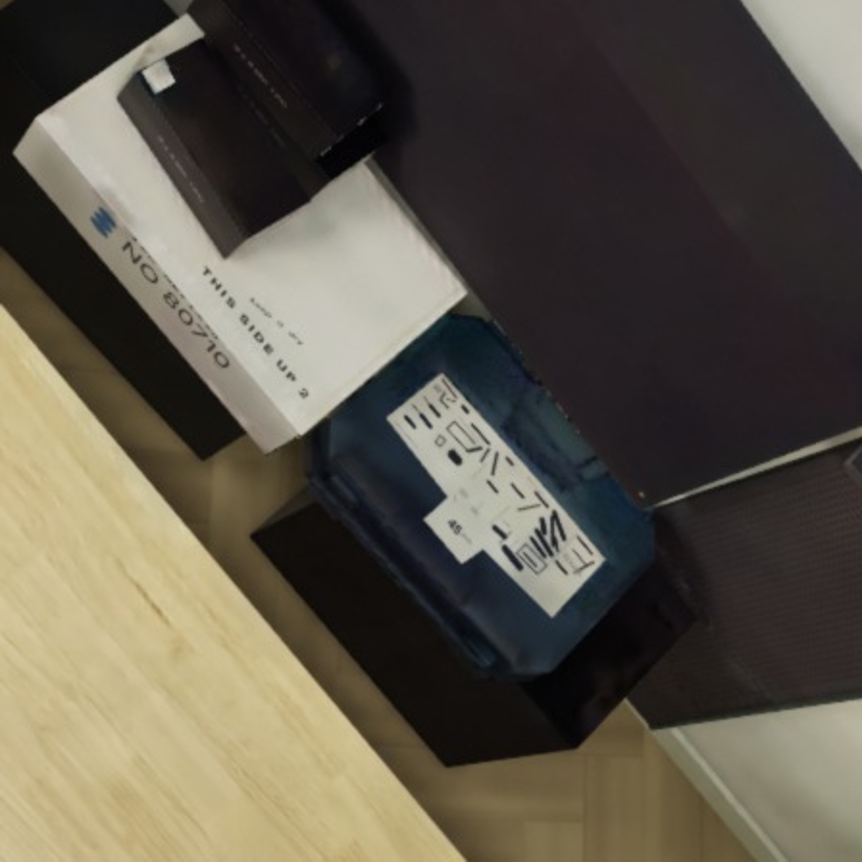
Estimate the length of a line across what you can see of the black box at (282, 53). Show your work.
True size ≈ 11.2 cm
Opposite edges: (246, 84), (328, 15)
Size in the image = √((328 - 246)² + (84 - 15)²) = 107 px
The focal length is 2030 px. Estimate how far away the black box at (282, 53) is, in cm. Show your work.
Depth = focal length · true size / size in the image = 2030 · 11.2 / 107 = 212.5 cm
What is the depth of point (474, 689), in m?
2.469
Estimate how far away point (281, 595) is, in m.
2.660
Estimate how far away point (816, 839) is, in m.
2.757
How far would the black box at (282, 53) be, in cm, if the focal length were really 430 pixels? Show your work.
Depth = focal length · true size / size in the image = 430 · 11.2 / 107 = 45.0 cm
